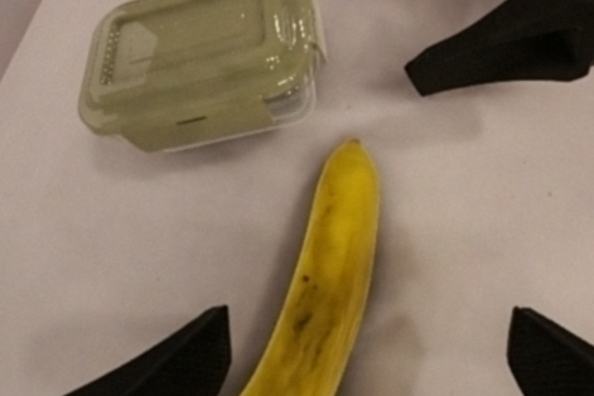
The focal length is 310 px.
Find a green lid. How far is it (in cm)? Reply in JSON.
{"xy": [259, 11], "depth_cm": 17.4}
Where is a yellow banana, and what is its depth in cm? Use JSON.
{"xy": [313, 367], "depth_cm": 12.6}
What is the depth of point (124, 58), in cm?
18.0
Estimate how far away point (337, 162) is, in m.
0.162
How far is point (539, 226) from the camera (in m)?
0.164
